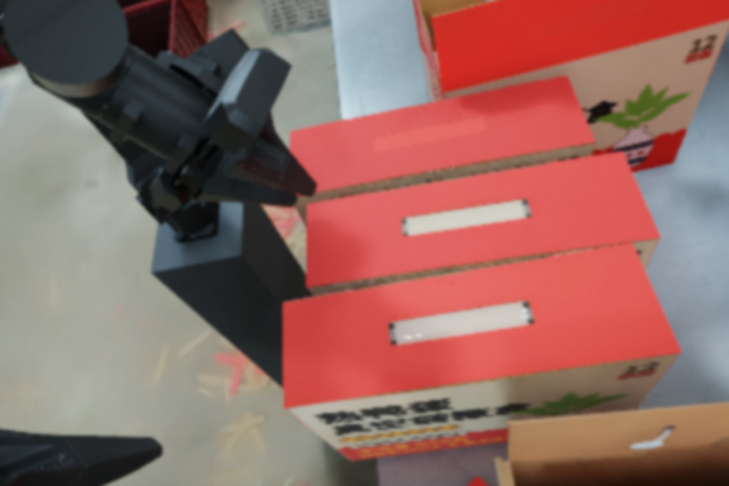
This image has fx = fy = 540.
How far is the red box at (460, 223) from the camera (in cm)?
43.8
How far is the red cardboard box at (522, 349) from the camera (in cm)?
38.2
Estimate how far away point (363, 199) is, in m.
0.491
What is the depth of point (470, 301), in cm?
41.1
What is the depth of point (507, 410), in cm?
44.7
